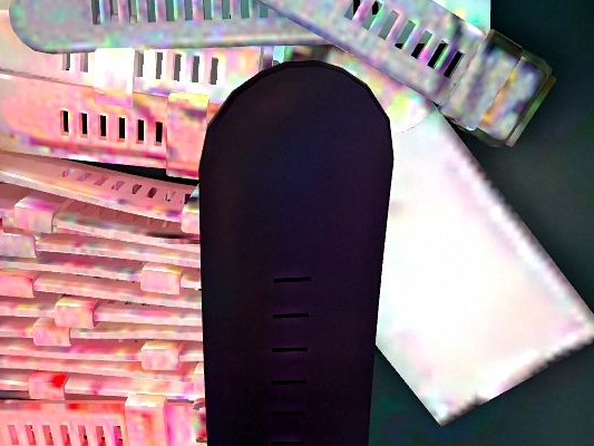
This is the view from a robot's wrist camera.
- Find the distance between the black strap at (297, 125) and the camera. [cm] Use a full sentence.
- The black strap at (297, 125) lies at roughly 6.4 centimeters from the camera.
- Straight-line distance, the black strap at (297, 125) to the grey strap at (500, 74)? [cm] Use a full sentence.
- The 3D distance between the black strap at (297, 125) and the grey strap at (500, 74) comes to 11.8 centimeters.
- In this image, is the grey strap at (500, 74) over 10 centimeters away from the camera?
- Yes
